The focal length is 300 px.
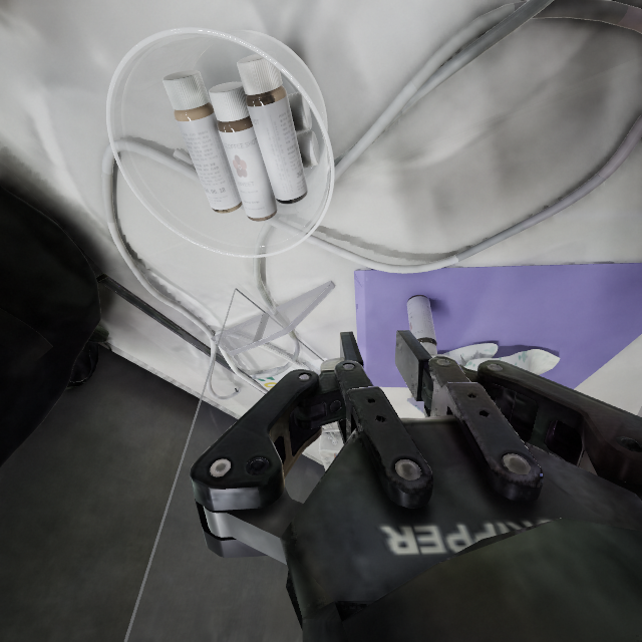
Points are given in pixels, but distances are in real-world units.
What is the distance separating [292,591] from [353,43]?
0.817 ft

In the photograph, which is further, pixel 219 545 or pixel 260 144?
pixel 260 144

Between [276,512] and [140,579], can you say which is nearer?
[276,512]

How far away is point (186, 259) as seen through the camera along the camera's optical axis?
1.059 ft

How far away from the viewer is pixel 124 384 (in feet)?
1.67

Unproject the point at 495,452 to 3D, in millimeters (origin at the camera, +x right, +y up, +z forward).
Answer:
(42, -32, 74)

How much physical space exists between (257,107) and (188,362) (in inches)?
16.90

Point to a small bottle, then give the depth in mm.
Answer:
(266, 100), 162 mm

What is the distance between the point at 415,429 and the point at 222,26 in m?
0.24

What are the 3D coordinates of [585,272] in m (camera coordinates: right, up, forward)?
(0.248, 0.046, 0.284)

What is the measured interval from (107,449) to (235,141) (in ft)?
1.64

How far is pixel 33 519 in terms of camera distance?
0.37m

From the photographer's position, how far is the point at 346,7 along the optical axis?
165mm

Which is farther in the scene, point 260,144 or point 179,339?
point 179,339

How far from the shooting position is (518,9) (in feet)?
0.50

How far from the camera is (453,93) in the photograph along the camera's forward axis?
19.1cm

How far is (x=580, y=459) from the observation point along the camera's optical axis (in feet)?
0.30

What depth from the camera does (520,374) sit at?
11.4cm
